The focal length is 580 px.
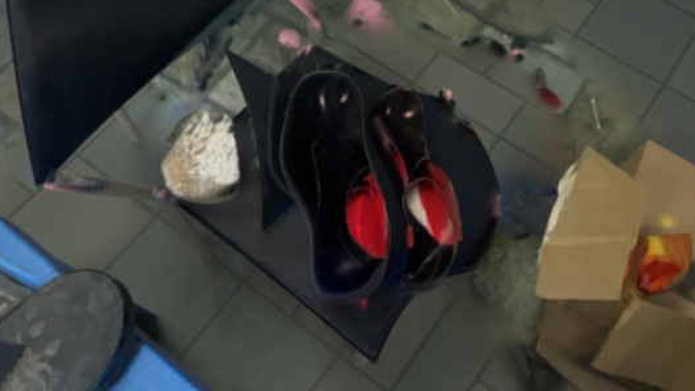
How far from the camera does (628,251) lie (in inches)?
28.54

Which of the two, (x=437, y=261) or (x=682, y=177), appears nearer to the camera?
(x=437, y=261)

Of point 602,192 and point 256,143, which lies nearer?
point 256,143

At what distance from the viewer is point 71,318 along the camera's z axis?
44.2 cm

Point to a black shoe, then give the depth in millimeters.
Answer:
(337, 215), 613 millimeters

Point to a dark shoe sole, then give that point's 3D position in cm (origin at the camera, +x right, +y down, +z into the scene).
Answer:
(62,322), at (-21.4, 9.5, 44.1)

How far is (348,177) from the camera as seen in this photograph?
620mm

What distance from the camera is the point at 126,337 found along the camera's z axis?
0.44m

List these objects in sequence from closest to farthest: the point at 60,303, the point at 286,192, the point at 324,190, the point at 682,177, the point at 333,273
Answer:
the point at 60,303 < the point at 333,273 < the point at 324,190 < the point at 286,192 < the point at 682,177

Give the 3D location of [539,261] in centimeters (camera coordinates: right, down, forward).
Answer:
(25.2, 8.7, 74.6)

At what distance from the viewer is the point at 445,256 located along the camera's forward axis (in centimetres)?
60.2

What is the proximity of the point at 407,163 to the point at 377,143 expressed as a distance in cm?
7.4

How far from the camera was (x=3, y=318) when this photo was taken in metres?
0.44

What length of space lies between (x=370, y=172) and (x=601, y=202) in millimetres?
358

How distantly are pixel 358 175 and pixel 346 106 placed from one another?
0.385 ft

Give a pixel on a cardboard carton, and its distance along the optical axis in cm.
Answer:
[656, 352], 71.8 cm

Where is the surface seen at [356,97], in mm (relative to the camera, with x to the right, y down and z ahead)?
(11, -121, 716)

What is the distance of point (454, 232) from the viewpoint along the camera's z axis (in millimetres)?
597

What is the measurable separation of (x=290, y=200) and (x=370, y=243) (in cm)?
14.2

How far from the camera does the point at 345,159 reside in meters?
0.63
